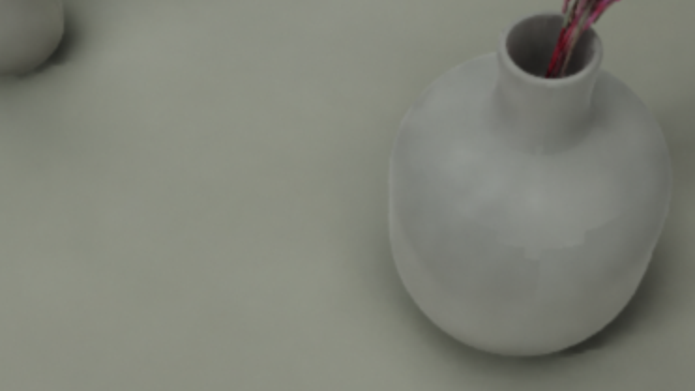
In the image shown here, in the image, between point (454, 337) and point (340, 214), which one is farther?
point (340, 214)

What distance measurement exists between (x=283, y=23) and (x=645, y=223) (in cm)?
17.6

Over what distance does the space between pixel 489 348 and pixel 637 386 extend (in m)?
0.044

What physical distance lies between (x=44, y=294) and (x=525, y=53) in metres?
0.172

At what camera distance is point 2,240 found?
306 millimetres

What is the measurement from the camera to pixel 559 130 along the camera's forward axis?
217mm

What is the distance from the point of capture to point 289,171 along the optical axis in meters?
0.315

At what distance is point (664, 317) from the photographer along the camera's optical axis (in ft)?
0.910

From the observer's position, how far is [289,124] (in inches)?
12.83

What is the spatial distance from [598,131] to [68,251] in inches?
6.95

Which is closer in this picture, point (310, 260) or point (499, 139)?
point (499, 139)

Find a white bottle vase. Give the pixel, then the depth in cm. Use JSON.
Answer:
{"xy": [579, 197], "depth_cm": 22.1}

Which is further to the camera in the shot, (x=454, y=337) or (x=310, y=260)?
(x=310, y=260)

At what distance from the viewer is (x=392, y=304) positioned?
28.5cm

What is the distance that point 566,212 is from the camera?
22.0 centimetres

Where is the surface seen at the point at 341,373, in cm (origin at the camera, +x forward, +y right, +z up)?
(27.3, -0.2, -5.3)

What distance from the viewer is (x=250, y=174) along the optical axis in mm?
315

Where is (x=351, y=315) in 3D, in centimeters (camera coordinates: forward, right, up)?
(28.3, 0.1, -3.7)
